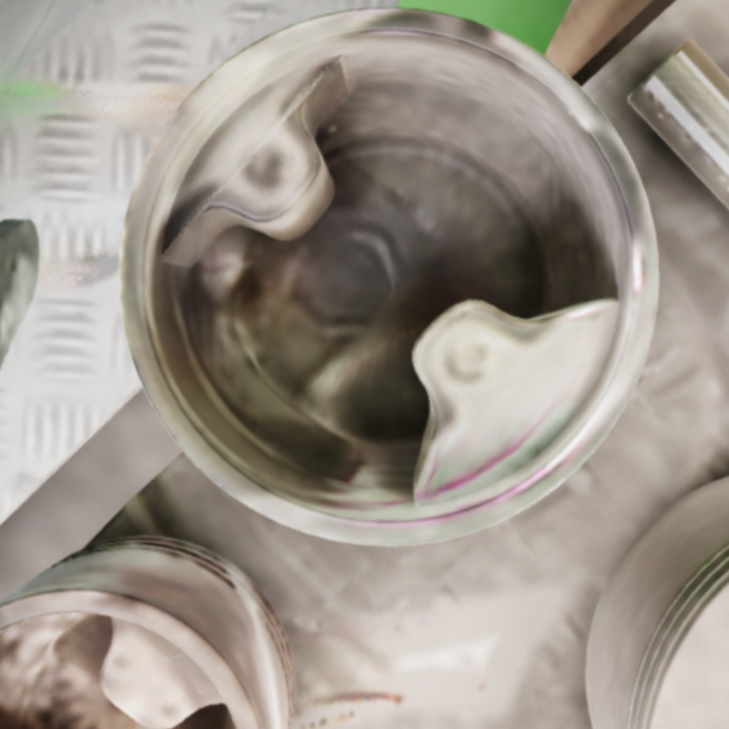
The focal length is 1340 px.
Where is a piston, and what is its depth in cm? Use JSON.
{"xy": [383, 209], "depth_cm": 24.4}
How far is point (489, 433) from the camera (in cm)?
20.1
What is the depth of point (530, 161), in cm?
23.0
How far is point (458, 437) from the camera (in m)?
0.20
